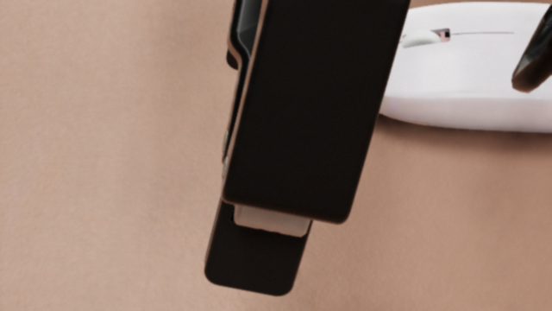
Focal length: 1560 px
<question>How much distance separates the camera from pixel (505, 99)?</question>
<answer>547mm</answer>
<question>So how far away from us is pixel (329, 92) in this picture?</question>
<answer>310mm</answer>
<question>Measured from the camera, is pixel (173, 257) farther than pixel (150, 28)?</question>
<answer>no</answer>
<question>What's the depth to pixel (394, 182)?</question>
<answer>540mm</answer>
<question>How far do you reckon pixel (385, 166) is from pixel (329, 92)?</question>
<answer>239mm</answer>
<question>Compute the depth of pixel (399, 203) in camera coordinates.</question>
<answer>532mm</answer>
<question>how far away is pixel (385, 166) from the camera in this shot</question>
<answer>547mm</answer>
